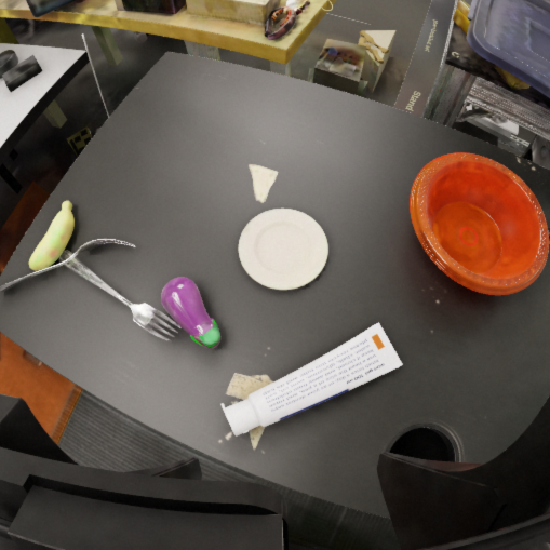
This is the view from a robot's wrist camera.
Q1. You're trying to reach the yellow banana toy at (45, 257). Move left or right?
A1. left

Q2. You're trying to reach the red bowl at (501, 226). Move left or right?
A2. right

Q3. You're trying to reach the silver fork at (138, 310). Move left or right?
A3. left

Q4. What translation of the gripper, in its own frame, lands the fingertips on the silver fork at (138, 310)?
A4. 151 mm left, 57 mm down, 243 mm forward

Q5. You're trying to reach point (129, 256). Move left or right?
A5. left

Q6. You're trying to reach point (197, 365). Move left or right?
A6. left

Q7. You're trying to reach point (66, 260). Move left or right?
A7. left

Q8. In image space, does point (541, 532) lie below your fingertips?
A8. yes

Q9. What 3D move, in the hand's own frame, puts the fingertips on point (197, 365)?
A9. 84 mm left, 98 mm down, 206 mm forward

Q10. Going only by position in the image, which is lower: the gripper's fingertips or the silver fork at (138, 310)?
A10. the gripper's fingertips

